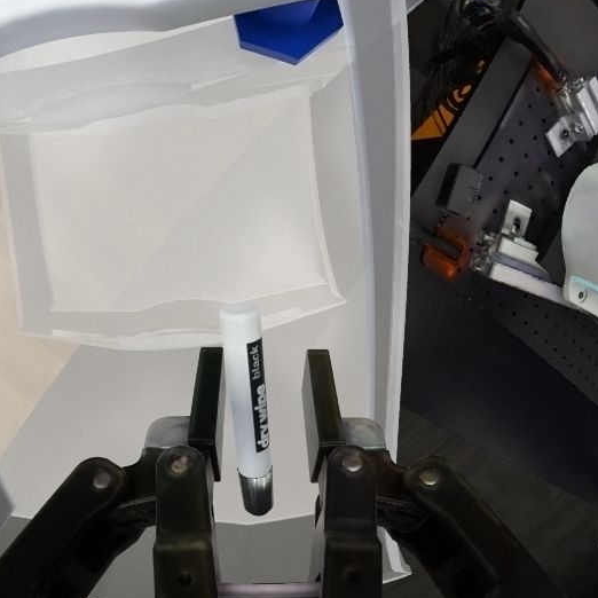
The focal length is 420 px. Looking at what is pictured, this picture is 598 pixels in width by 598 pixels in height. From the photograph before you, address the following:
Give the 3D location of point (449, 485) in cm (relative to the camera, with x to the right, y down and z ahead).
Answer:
(3.7, 4.5, 9.1)

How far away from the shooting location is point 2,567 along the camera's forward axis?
0.061 meters

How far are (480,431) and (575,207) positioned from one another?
319 mm

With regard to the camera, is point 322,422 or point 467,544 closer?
point 467,544

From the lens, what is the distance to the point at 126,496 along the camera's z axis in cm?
8.7

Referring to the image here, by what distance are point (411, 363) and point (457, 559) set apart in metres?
0.401

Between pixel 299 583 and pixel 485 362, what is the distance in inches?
18.74

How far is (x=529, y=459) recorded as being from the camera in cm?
56.4

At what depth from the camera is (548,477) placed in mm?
588

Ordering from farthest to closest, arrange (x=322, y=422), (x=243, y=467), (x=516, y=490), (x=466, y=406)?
1. (x=516, y=490)
2. (x=466, y=406)
3. (x=243, y=467)
4. (x=322, y=422)

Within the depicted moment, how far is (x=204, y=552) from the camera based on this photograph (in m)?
0.070

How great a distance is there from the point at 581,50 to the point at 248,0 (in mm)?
524

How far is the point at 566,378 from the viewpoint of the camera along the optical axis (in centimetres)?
52.3

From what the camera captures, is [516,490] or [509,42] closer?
[509,42]

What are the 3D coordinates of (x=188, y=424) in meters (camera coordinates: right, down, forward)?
(-0.029, 0.034, 0.106)

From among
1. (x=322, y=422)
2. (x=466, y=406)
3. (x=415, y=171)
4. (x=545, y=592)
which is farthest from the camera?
(x=415, y=171)

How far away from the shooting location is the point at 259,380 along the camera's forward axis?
18.6 cm

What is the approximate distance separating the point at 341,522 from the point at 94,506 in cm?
5.5

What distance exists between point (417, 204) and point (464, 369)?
21.1cm

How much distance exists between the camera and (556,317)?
0.474 m

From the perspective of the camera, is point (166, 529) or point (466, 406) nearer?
point (166, 529)

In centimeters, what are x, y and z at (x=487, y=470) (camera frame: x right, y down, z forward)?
(78.6, 69.2, 151.8)

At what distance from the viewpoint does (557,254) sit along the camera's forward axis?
0.381 metres
